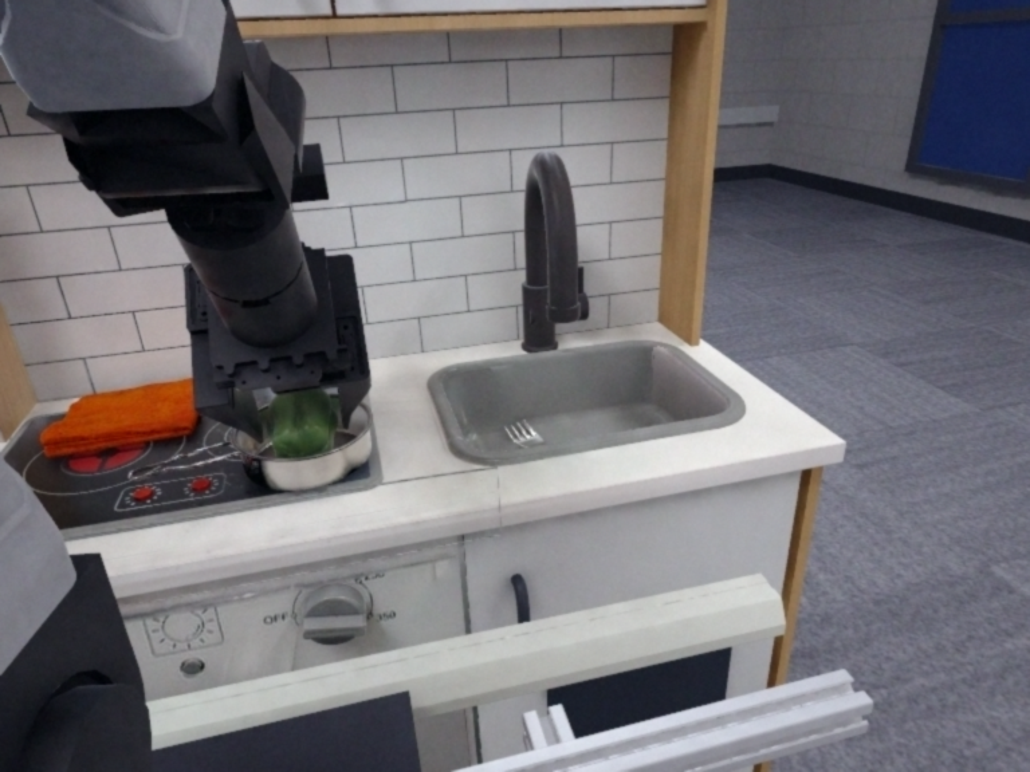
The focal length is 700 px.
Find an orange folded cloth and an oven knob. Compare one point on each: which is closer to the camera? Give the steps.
Orange folded cloth: pixel (153, 406), depth ≈ 57.7 cm
Oven knob: pixel (319, 622), depth ≈ 44.1 cm
Comparison: 44.1 < 57.7
Closer: oven knob
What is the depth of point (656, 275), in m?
0.72
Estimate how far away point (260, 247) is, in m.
0.34
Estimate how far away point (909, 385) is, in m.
2.02
